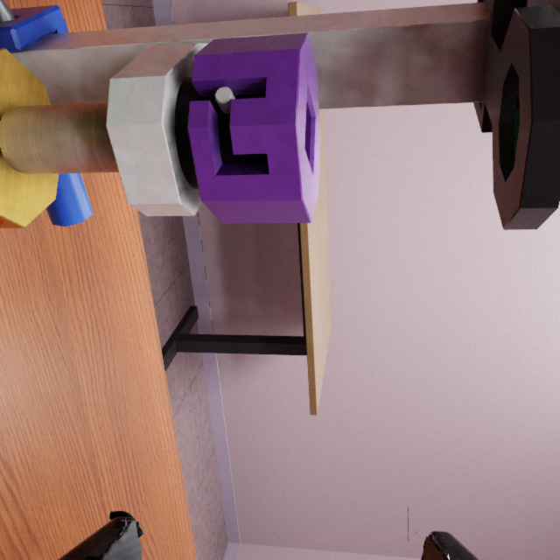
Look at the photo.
point <99, 430> depth from viewpoint	50.0 cm
range point <291, 190> to point <99, 430>	43.2 cm
distance point <556, 203> to point <223, 80>	7.5 cm
camera depth of point <556, 203>	11.9 cm
